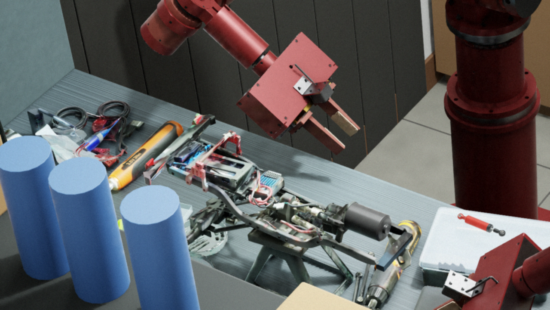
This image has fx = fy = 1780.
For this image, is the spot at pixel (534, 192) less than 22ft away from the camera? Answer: Yes
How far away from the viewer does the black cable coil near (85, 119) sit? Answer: 8.9ft
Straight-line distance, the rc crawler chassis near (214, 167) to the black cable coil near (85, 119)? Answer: 1.4ft
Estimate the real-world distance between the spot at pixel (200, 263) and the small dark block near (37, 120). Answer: 2.7ft
